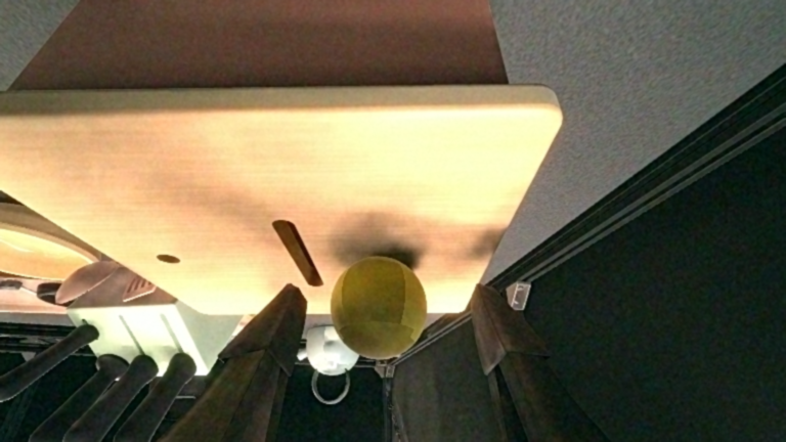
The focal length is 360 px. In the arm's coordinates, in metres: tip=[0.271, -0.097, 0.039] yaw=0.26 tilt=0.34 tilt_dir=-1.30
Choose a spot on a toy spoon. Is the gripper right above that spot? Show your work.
Toy spoon: pixel (96, 269)
Spot straight below the gripper: (388, 264)
Gap right in the picture: about -0.186 m
Gap up in the picture: about -0.079 m
Picture right, in the arm's axes = (cos(yaw), sin(yaw)) = (cos(0.26), sin(0.26)) = (0.966, 0.257)
Picture up, in the arm's axes = (-sin(yaw), cos(yaw)) = (-0.257, 0.966)
Move = gap right * picture right + gap up * picture up = -0.186 * (0.966, 0.257) + (-0.079) * (-0.257, 0.966) = (-0.159, -0.124) m
New position = tip + move = (0.271, -0.097) + (-0.159, -0.124) = (0.112, -0.221) m
Distance to move = sqrt((-0.159)^2 + (-0.124)^2) = 0.202 m
Lined up (within 0.02 m)? 0.202 >= 0.02, so no
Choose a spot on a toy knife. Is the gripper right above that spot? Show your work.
Toy knife: pixel (87, 335)
Spot straight below the gripper: (388, 264)
Gap right in the picture: about -0.186 m
Gap up in the picture: about -0.094 m
Picture right, in the arm's axes = (cos(yaw), sin(yaw)) = (cos(0.26), sin(0.26)) = (0.966, 0.257)
Picture up, in the arm's axes = (-sin(yaw), cos(yaw)) = (-0.257, 0.966)
Move = gap right * picture right + gap up * picture up = -0.186 * (0.966, 0.257) + (-0.094) * (-0.257, 0.966) = (-0.156, -0.139) m
New position = tip + move = (0.271, -0.097) + (-0.156, -0.139) = (0.115, -0.236) m
Distance to move = sqrt((-0.156)^2 + (-0.139)^2) = 0.209 m
Lined up (within 0.02 m)? 0.209 >= 0.02, so no
